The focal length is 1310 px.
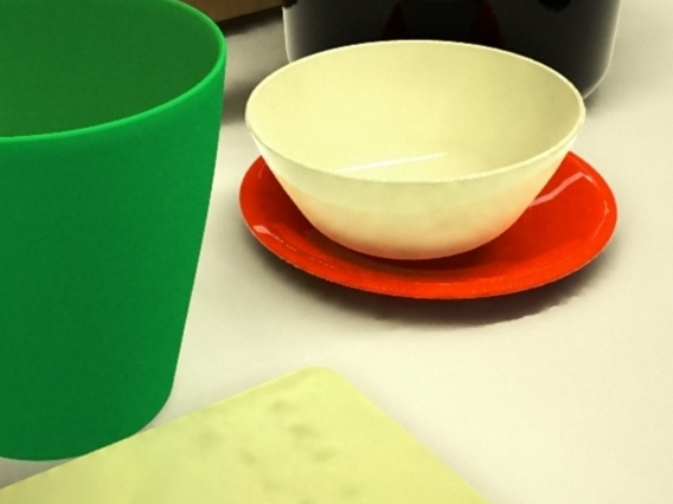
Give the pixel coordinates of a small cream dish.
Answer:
[390,161]

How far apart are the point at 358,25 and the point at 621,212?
0.305ft

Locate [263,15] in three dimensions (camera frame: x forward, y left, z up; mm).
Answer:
(485, 27, 88)

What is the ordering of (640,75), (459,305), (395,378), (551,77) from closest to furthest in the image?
(395,378), (459,305), (551,77), (640,75)

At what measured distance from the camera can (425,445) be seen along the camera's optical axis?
27.4 centimetres

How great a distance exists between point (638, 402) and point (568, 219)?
7.0cm

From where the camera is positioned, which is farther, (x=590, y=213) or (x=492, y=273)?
(x=590, y=213)

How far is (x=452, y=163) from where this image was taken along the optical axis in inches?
14.14

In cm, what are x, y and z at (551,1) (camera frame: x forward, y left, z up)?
(37.5, -6.2, 7.2)

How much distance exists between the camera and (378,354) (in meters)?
0.302

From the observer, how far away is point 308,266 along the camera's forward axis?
31.5 cm

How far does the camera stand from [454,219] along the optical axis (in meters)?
0.303

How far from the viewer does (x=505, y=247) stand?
13.26 inches

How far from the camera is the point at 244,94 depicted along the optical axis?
1.392 ft

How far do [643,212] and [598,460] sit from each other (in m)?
0.108

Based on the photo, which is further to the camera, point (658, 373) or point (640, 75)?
point (640, 75)

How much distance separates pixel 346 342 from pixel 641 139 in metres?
0.142

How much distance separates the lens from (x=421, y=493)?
0.820 feet
